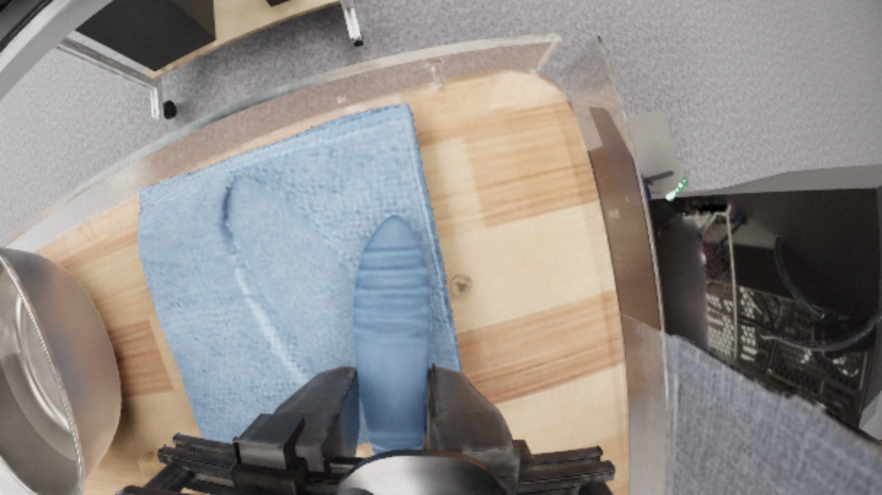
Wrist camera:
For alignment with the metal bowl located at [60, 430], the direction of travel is left.
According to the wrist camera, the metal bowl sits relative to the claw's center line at 4.8 cm down.
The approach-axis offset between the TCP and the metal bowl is 0.7 cm.
